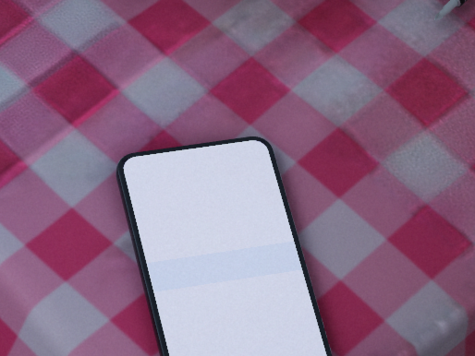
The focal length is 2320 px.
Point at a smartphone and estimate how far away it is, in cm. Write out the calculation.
Position in the image: (237, 330)
Endpoints: (149, 315), (309, 275)
Apparent span = sqrt((309 - 149)^2 + (315 - 275)^2) = 165 px
Actual span ≈ 8.0 cm
Distance from the camera = focal length * actual span / apparent span = 2320 * 8.0 / 165 = 112.5 cm
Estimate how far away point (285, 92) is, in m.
1.163
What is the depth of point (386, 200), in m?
1.135
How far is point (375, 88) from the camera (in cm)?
116.9
